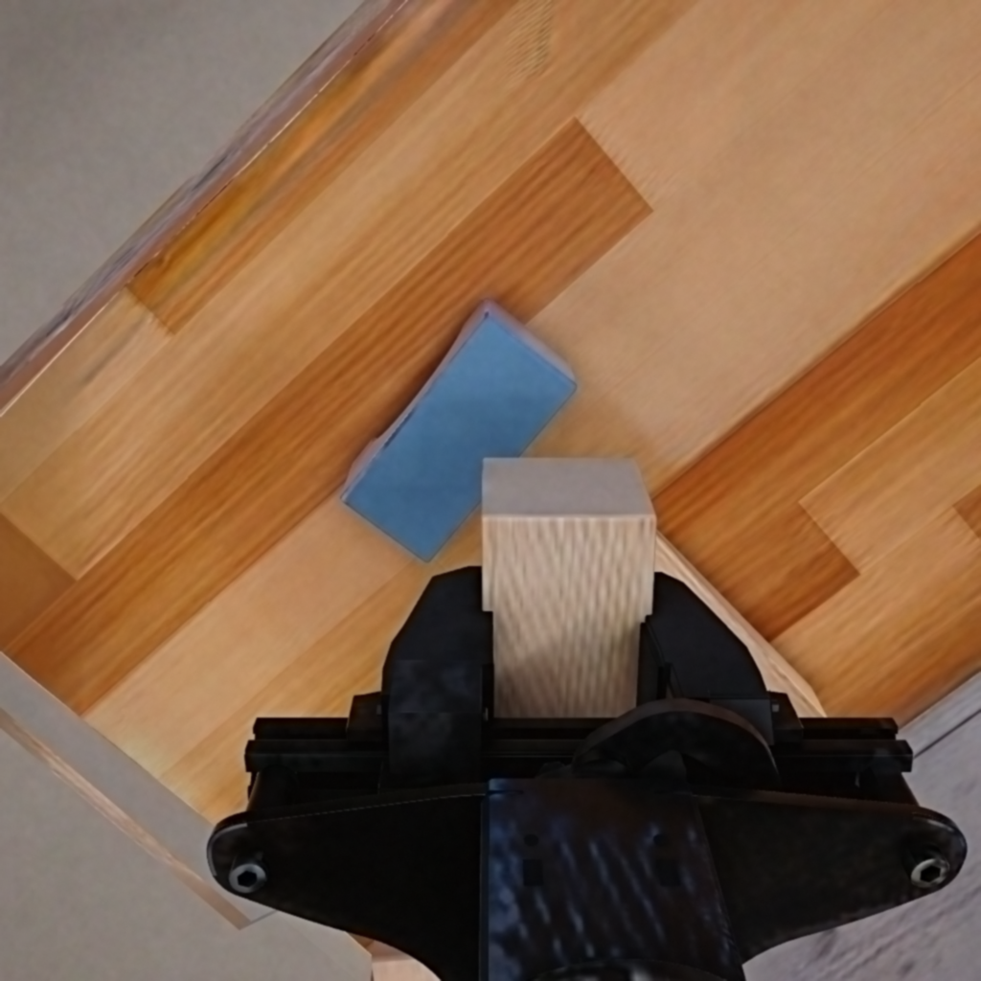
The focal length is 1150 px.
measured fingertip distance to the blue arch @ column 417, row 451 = 87 mm
